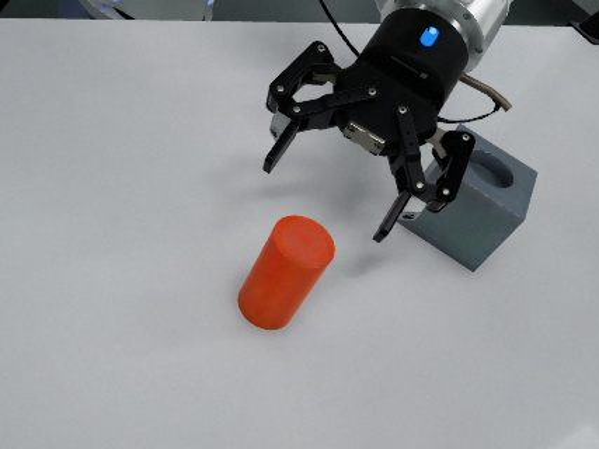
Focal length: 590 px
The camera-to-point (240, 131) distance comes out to 58.3cm.
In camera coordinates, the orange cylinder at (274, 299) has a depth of 41.4cm.
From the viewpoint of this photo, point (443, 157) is 44.5cm away.
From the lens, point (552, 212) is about 70.3cm away.
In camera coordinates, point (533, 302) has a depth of 58.2cm.
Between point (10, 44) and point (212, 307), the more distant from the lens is point (10, 44).
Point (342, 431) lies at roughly 41.1cm from the camera.
